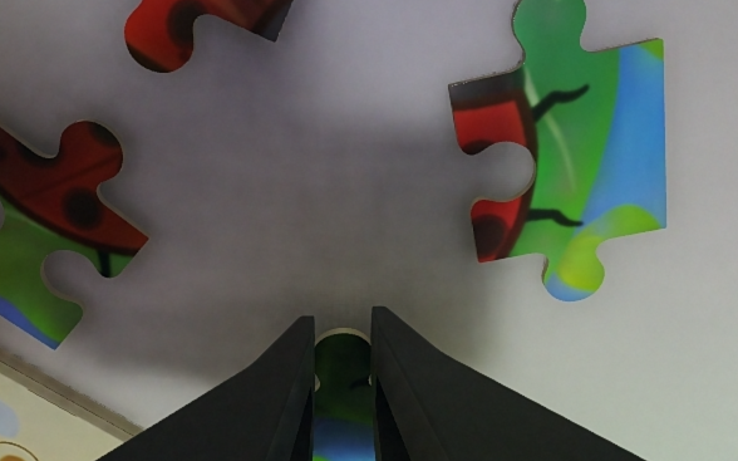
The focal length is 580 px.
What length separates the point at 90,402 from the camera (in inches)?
5.85

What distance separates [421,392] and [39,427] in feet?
0.40

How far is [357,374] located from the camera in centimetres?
12.1

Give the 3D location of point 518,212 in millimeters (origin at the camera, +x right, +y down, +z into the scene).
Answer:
(33, -4, 128)

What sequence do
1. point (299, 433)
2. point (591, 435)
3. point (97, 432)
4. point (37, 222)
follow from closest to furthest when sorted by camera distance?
point (591, 435)
point (299, 433)
point (37, 222)
point (97, 432)

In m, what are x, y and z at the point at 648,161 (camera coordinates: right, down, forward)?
(0.059, -0.015, 0.125)

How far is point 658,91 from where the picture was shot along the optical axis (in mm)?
118

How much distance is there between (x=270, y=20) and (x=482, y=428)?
84mm

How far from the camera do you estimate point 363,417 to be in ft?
0.41

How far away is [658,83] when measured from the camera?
0.12 meters

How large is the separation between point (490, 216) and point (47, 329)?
10.9cm

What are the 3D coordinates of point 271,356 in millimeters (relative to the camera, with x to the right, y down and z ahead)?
(-15, 19, 88)

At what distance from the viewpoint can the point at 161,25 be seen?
10.8 centimetres

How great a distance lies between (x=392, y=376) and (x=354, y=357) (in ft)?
0.12

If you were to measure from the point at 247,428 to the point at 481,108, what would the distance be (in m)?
0.08

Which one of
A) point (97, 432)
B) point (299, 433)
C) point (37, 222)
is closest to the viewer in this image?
point (299, 433)

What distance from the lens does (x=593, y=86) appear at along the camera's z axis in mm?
117

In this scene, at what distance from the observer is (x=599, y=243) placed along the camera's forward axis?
0.435 feet

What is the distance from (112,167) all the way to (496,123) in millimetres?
81

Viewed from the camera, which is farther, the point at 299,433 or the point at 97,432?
the point at 97,432

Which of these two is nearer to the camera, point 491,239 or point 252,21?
point 252,21

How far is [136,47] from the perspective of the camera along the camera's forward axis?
0.11 meters

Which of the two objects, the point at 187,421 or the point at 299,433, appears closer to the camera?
the point at 187,421
